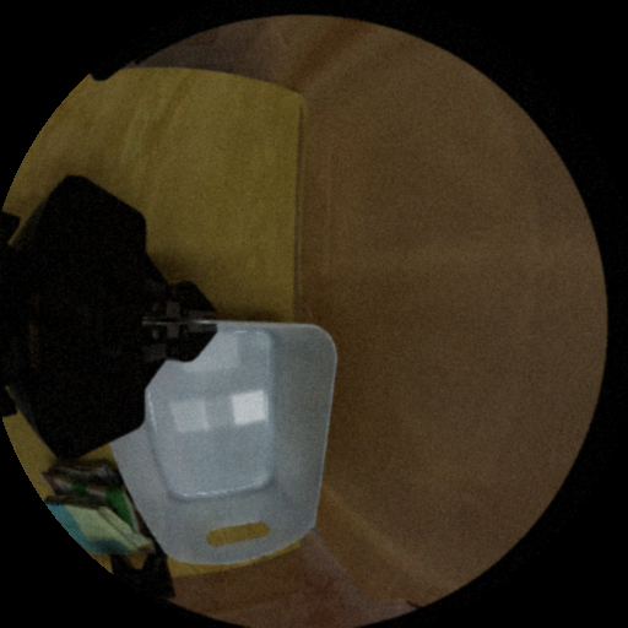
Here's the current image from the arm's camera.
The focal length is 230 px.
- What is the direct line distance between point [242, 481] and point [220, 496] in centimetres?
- In the real scene, point [242, 481] and point [220, 496] are separated by 4.6 cm, point to point.
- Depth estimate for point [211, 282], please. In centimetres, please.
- The z-distance from the camera to point [211, 282] is 24.4 cm.
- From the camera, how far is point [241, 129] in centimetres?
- Seen from the camera, point [241, 129] lies at a depth of 23.2 cm.
